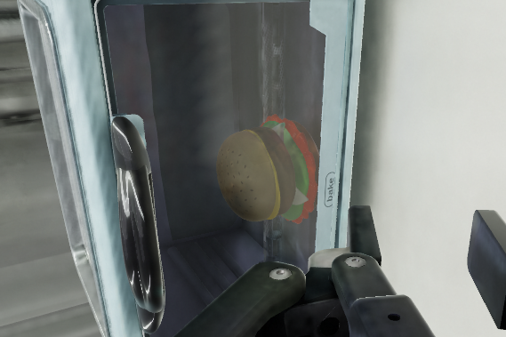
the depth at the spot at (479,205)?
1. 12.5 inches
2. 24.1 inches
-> 1. 12.5 inches
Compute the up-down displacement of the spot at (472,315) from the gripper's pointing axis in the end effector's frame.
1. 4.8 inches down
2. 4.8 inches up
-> 1. 4.8 inches down
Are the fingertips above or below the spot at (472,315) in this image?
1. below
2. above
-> 2. above
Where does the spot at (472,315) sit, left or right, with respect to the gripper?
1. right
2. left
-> 1. right
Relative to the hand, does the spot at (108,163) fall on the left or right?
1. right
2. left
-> 2. left
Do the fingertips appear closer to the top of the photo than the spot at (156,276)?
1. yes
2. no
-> 1. yes
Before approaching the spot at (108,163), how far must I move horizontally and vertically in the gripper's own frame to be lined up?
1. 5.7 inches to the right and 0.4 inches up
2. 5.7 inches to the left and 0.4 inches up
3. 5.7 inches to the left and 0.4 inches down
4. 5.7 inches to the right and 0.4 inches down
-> 3. 5.7 inches to the left and 0.4 inches down
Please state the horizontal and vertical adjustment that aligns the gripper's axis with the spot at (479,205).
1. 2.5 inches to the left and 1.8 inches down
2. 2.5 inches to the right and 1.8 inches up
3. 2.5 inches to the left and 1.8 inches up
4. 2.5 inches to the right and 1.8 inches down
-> 4. 2.5 inches to the right and 1.8 inches down
